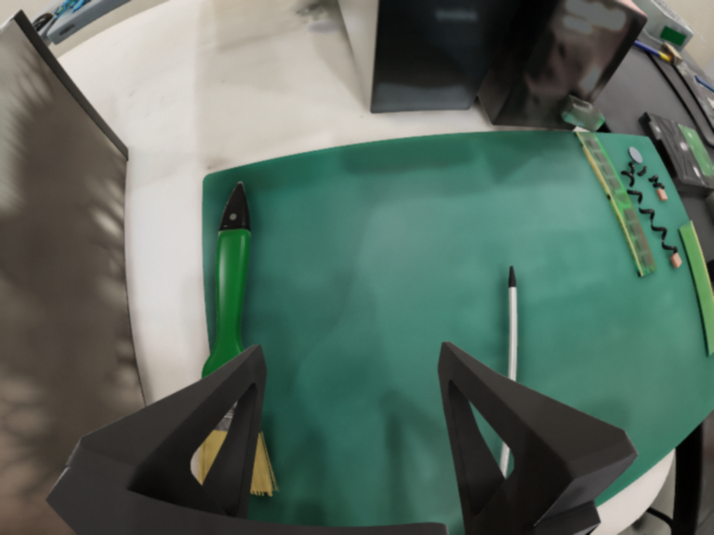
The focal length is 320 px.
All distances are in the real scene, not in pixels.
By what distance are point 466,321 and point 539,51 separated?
0.186 m

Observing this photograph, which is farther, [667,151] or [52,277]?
[667,151]

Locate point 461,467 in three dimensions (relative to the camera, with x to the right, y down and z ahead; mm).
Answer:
(34, 65, 86)

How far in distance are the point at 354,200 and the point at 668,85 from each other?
2.021 ft

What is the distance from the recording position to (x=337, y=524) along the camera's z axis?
0.150 metres

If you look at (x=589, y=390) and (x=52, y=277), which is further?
(x=589, y=390)

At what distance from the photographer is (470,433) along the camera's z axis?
0.092 meters

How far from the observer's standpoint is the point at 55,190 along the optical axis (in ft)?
0.413

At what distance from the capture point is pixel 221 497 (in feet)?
0.249

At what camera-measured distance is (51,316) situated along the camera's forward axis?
0.109m

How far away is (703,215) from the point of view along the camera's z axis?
225mm

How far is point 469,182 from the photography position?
213 mm

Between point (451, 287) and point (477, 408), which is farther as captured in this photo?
point (451, 287)

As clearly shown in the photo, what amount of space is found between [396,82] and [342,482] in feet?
0.869

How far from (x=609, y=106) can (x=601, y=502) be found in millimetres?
405

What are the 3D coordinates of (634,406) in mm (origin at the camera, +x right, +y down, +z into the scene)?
(213, 107, 164)

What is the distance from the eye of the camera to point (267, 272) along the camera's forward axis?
0.639 feet
